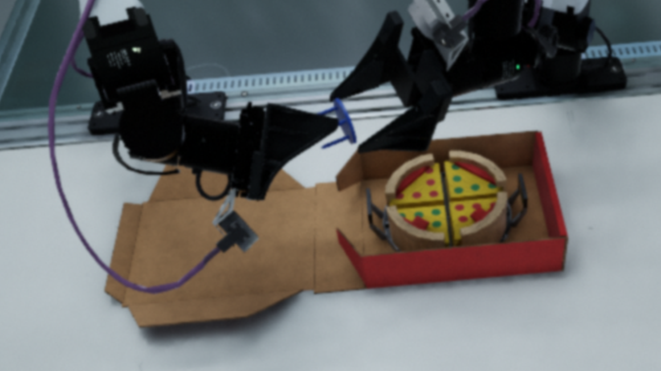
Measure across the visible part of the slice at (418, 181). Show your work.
Actual size: about 7.6 cm
Opposite edges: (385, 186), (440, 178)
Size in pixels = sqrt((440 - 385)^2 + (186 - 178)^2) = 56 px
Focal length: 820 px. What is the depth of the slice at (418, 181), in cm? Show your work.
Distance from the camera = focal length * actual size / size in pixels = 820 * 7.6 / 56 = 111.3 cm
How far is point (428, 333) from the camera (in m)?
0.973
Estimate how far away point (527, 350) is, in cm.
95.2
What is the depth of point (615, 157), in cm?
115.4
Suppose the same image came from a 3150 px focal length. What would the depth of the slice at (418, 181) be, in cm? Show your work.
Distance from the camera = focal length * actual size / size in pixels = 3150 * 7.6 / 56 = 427.5 cm
